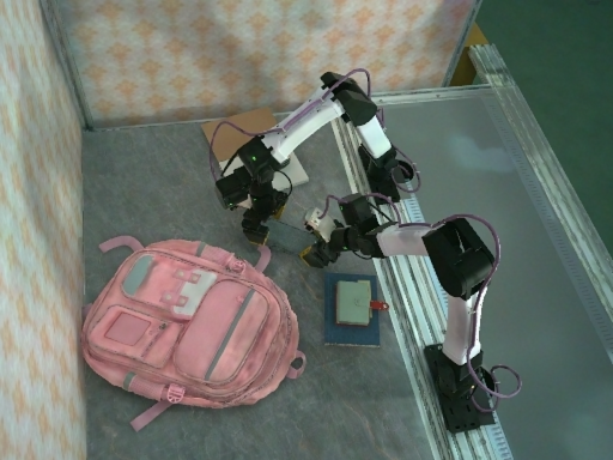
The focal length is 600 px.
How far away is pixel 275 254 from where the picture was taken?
1.485m

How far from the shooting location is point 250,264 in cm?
146.4

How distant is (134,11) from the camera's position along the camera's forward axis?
1432 millimetres

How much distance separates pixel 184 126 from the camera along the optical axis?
5.520 feet

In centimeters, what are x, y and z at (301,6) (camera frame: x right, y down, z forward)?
(-1.4, -57.1, 152.3)

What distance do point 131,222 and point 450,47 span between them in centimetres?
103.9

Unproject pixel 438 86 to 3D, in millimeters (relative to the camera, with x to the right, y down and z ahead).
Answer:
(418, -452, 1884)

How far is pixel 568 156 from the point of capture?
2834 millimetres

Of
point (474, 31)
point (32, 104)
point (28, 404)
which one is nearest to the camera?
point (28, 404)

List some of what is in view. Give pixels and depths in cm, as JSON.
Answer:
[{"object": "pink backpack", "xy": [153, 319], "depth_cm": 130.5}, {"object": "dark blue book", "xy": [368, 334], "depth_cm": 137.7}, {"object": "green wallet", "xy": [350, 310], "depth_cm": 137.2}]

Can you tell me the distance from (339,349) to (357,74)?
838 millimetres

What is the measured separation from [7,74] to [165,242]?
546 mm

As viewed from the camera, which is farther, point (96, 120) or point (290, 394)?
point (96, 120)

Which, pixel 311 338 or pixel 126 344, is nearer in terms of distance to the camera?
pixel 126 344

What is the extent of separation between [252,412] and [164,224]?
0.524 meters

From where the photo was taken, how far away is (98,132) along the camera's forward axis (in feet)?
5.383

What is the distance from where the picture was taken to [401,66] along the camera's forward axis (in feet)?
5.825

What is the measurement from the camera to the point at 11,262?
0.898 metres
